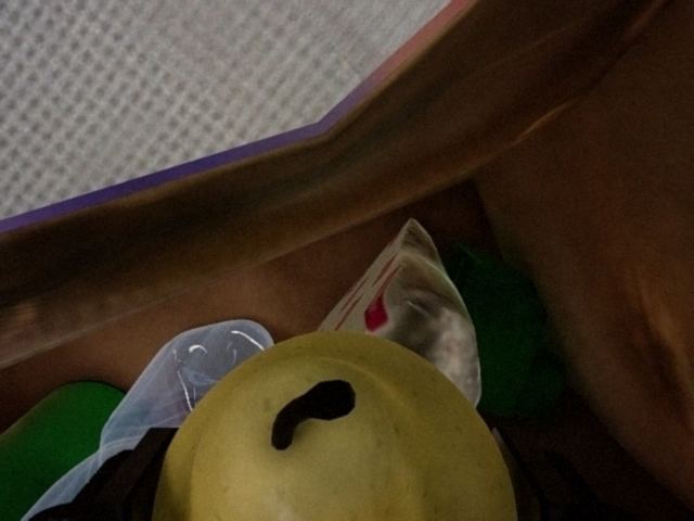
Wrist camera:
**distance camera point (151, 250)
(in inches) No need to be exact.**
3 inches

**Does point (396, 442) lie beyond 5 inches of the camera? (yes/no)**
No

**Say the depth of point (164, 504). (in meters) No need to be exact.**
0.12 meters

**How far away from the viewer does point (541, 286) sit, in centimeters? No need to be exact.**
26 centimeters

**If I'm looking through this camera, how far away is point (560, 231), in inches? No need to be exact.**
8 inches

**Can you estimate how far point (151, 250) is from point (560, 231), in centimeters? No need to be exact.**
15 centimeters

